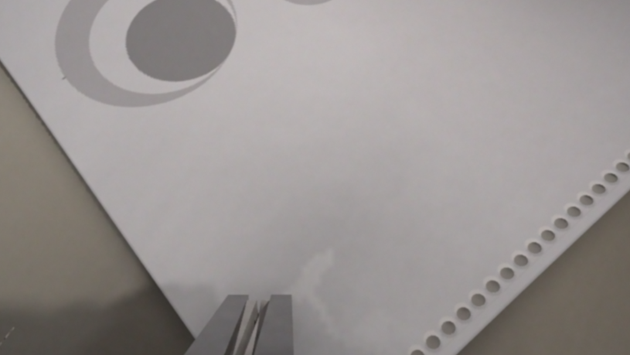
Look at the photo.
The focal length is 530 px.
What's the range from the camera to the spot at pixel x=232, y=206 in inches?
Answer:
6.9 inches
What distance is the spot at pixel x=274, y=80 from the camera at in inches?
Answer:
7.7 inches
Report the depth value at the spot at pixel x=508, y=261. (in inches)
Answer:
6.1 inches
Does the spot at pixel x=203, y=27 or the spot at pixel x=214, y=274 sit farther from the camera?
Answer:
the spot at pixel x=203, y=27
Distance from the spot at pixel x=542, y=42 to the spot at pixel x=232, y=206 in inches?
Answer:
5.2 inches
